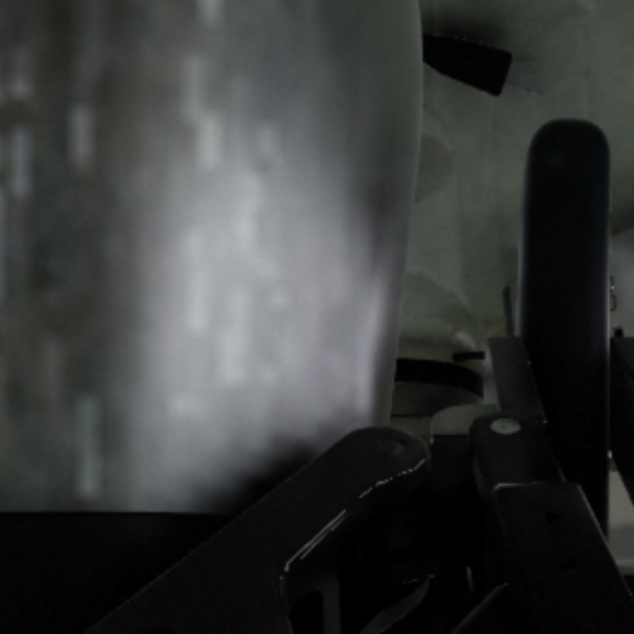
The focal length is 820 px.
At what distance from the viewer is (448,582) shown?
0.145 m

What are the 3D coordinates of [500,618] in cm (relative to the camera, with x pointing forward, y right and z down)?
(8.8, 2.0, 3.4)

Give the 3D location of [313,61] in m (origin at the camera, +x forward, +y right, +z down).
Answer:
(0.148, 0.000, -0.044)

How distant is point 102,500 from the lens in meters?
0.117

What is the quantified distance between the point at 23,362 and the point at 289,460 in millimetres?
42

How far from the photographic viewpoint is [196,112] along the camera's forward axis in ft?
0.435

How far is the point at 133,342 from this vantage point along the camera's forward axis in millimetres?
122

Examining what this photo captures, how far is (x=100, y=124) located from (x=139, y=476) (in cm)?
5.1

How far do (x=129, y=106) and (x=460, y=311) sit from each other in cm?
51.5

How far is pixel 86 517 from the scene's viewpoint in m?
0.114

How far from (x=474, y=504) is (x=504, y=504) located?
0.078 feet

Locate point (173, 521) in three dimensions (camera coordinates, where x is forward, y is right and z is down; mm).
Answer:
(118, -20, 29)

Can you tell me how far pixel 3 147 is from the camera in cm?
12.3

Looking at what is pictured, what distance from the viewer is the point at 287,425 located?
13.4cm

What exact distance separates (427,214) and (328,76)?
13.36 inches

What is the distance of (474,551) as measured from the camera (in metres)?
0.123

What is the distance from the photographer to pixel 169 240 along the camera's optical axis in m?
0.127
